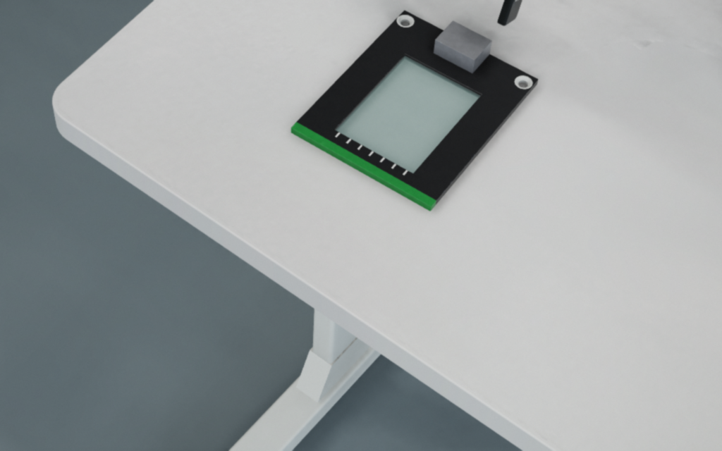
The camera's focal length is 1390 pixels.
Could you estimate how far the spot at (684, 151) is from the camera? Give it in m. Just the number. 1.048
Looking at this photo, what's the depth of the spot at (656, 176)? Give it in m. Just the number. 1.032
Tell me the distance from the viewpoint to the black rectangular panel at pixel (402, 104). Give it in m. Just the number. 1.056
